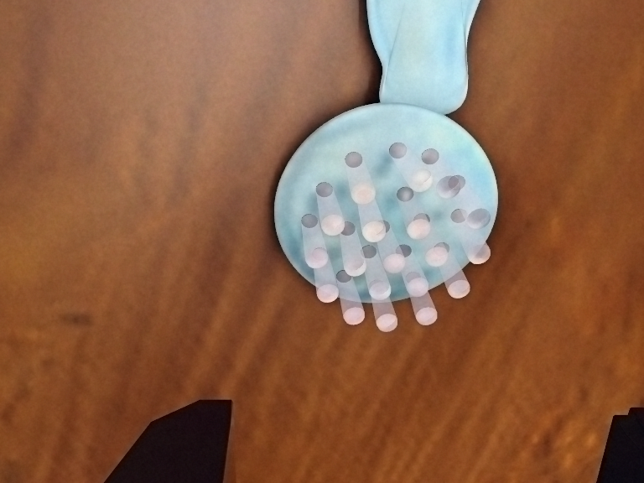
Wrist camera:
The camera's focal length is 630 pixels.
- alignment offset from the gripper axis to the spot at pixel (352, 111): 0.9 cm to the left, then 4.1 cm up
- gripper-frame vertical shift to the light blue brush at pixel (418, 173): 3.3 cm up
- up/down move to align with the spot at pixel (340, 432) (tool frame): 4.5 cm down
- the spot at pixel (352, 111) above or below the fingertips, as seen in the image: above
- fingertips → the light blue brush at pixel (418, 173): 4.3 cm
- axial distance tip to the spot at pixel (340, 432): 5.3 cm
